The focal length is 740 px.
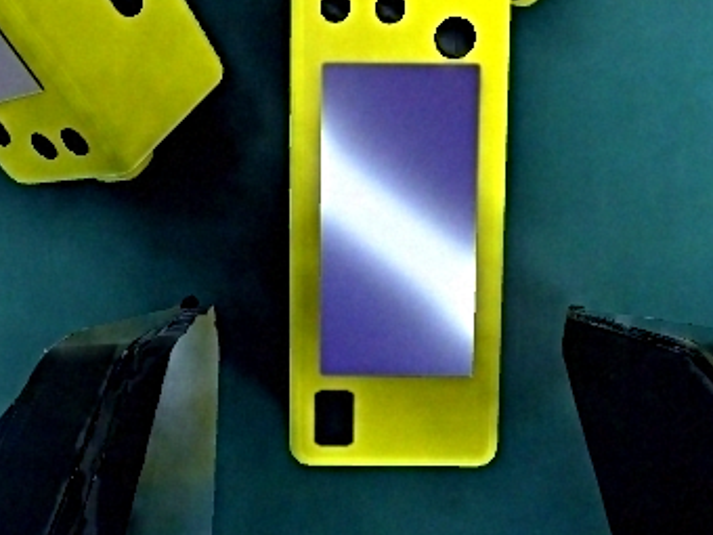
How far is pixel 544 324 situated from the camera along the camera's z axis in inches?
4.41

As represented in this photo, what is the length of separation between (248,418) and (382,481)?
0.074ft

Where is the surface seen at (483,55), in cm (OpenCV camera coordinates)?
(1.5, -2.5, 8.7)

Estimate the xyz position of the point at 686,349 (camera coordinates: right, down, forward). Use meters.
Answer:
(0.028, 0.007, 0.064)

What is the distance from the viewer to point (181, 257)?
10.8 centimetres

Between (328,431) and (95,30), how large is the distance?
0.052 meters

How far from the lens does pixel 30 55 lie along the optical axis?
0.070 metres

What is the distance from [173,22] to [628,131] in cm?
6.7

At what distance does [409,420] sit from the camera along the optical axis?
3.58 inches

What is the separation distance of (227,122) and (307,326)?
0.116 ft

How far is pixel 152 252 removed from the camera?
10.7 cm

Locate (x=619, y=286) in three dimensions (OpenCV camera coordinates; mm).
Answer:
(39, 3, 112)

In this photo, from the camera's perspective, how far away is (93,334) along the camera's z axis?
0.214 feet

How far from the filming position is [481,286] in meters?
0.090

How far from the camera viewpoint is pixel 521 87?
0.356 feet

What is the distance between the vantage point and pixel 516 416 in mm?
113

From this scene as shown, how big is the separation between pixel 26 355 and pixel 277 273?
0.040m

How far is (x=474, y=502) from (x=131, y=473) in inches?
3.11
